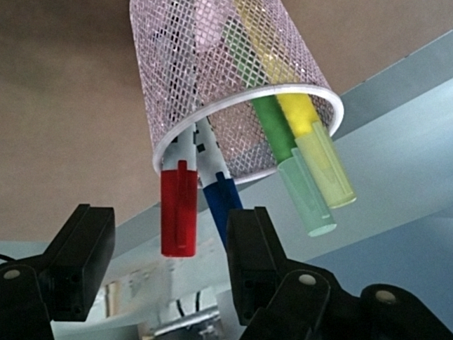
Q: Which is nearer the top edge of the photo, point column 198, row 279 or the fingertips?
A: the fingertips
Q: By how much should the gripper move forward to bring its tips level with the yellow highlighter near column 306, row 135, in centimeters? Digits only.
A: 2.1
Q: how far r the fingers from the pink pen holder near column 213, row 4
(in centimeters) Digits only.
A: 9.6
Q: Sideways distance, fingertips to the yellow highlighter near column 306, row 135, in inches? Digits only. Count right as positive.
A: 2.4
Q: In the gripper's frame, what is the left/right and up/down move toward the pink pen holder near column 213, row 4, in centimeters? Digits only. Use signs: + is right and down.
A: [1.7, -9.3]
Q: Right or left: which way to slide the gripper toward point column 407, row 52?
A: right
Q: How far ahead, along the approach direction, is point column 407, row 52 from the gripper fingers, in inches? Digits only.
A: 7.0
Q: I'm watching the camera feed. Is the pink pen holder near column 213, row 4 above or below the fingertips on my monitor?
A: above
